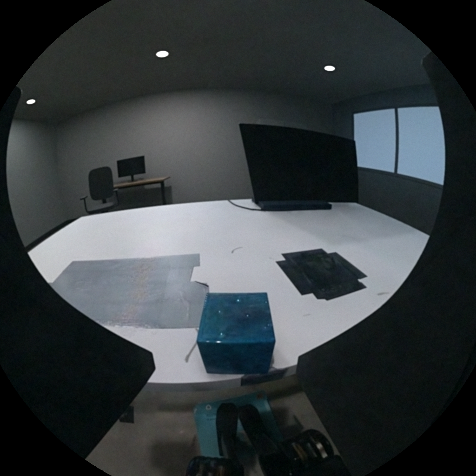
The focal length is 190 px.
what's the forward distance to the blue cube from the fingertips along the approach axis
About 45 mm.
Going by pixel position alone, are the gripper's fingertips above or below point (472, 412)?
Above.
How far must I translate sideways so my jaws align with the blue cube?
Left 5 mm.
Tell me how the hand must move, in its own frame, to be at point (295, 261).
Right 114 mm, up 27 mm, forward 258 mm.
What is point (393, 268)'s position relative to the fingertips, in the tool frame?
Right 325 mm, up 7 mm, forward 208 mm.
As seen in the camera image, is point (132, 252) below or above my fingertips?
Above.
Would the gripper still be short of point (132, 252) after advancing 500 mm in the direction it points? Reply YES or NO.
NO.
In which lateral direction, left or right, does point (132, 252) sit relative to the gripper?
Left.
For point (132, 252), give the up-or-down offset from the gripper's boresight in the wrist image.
Up 40 mm.
